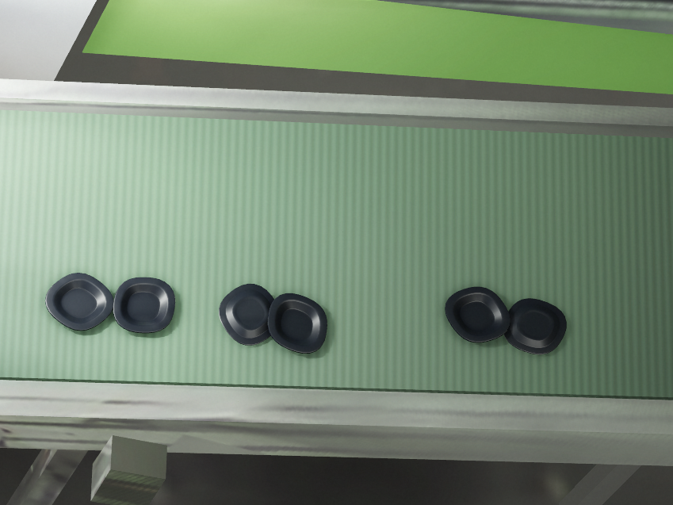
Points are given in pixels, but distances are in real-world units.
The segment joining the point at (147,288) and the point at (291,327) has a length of 0.15 m.
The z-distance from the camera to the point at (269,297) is 3.93 m.
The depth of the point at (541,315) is 3.97 m.
